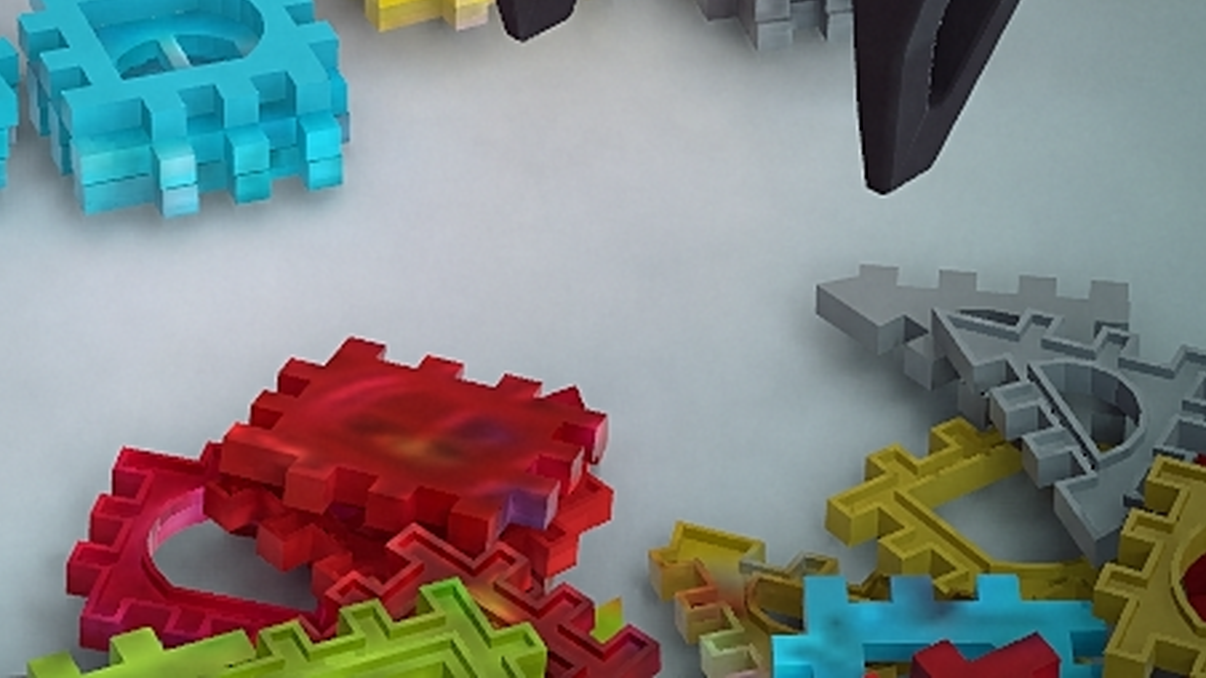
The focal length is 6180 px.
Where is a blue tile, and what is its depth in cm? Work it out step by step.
Position in the image: (249, 182)
Endpoints: (80, 203), (344, 165)
Span in pixels = sqrt((344 - 80)^2 + (203 - 165)^2) = 267 px
Actual span ≈ 4.7 cm
Depth = focal length * actual span / span in pixels = 6180 * 4.7 / 267 = 108.8 cm
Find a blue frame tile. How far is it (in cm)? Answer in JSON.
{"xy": [278, 12], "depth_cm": 109.6}
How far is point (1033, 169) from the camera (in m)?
1.087
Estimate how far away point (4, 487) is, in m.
1.006
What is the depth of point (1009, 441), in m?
1.006
